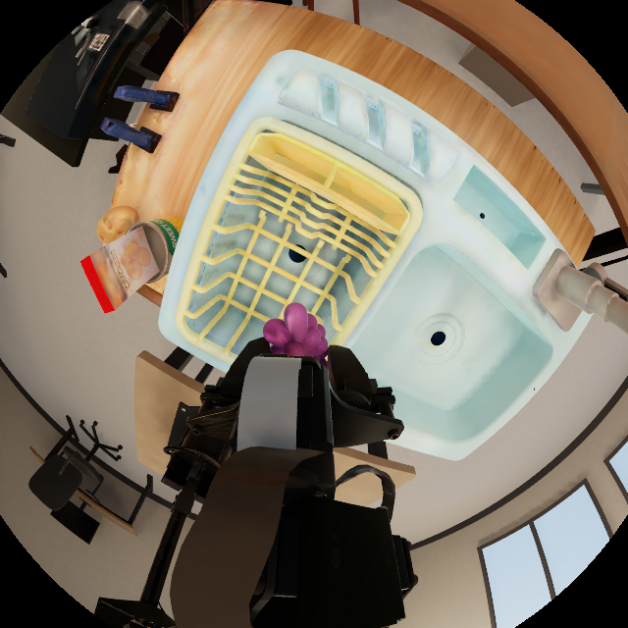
Now find how far the gray faucet at pixel <562, 306> is from the yellow dish rack at pixel <273, 151>. Reply in plain English.
About 28.0 cm.

In this picture, how far from the camera is pixel <269, 419>? Reply in plain English.
Depth: 6.0 cm.

Which lies at a shorter distance from the camera: the gray faucet at pixel <562, 306> or pixel <332, 398>? Reply in plain English.
Pretty sure it's pixel <332, 398>.

